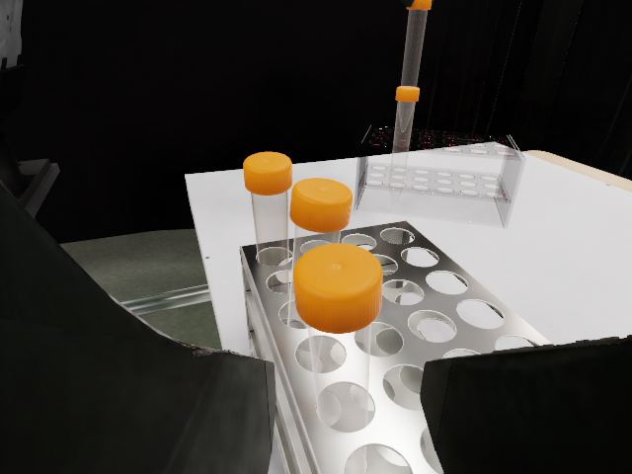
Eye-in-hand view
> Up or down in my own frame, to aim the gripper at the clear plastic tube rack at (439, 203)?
The gripper should go down.
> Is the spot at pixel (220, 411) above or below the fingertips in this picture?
The spot at pixel (220, 411) appears below the fingertips in the picture.
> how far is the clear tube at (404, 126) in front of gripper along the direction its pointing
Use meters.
That'd be 0.310 m.
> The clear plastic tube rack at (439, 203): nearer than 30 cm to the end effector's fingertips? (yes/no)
no
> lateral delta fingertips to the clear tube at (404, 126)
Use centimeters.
7.6 cm to the right, roughly.
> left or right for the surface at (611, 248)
Going by the photo, right.
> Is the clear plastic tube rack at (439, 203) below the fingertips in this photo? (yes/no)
No.
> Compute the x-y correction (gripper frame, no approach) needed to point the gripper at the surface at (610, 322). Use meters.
In the tool frame, pointing the fingers straight at the surface at (610, 322) calls for a shift of 0.197 m to the right and 0.099 m down.
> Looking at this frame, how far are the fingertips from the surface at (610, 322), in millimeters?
It's 269 mm.
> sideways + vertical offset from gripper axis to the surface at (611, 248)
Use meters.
Move 0.262 m to the right and 0.087 m down.
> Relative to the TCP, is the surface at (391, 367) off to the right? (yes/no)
yes
